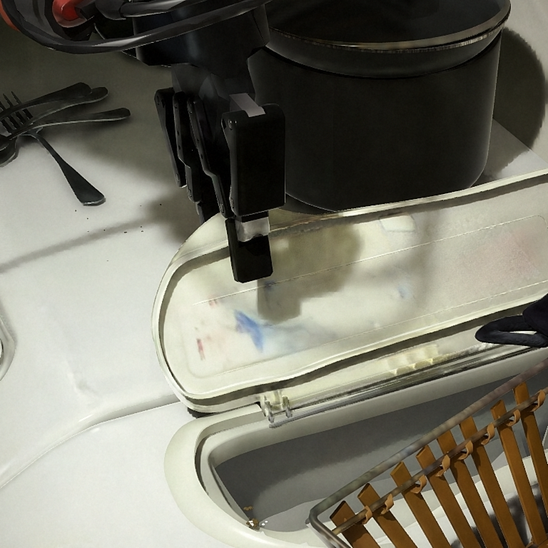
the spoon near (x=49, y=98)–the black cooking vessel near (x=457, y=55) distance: 0.357 metres
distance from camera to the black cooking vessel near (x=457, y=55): 0.860 metres
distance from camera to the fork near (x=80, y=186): 0.957 metres
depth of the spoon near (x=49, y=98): 1.047 metres
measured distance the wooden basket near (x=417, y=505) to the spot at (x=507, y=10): 0.421 metres
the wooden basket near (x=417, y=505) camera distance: 0.601 metres
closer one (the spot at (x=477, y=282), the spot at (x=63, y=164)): The spot at (x=477, y=282)
